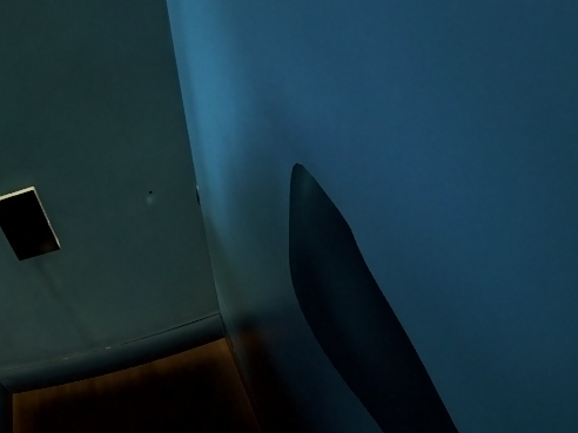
[request] is the spot at <519, 160> closer than 6cm to the camera
(A) No (B) Yes
[reply] (A)
[request] is the spot at <6, 83> closer than 20cm to the camera
(A) Yes (B) No
[reply] (B)
[request] is the spot at <315, 427> closer than 70cm to the camera
(A) No (B) Yes
[reply] (B)
[request] is the spot at <288, 129> closer than 40cm to the camera
(A) No (B) Yes
[reply] (B)
[request] is the spot at <523, 166> closer than 5.5cm to the camera
(A) Yes (B) No
[reply] (B)
[request] is the spot at <314, 190> closer than 36cm to the camera
(A) Yes (B) No
[reply] (A)
[request] How far is the spot at <405, 350> from me, looking through this camera?
(A) 5cm (B) 15cm (C) 8cm
[reply] (B)
[request] Could you work out the distance between the spot at <6, 83> and the spot at <315, 427>?
(A) 51cm (B) 34cm (C) 23cm
[reply] (A)
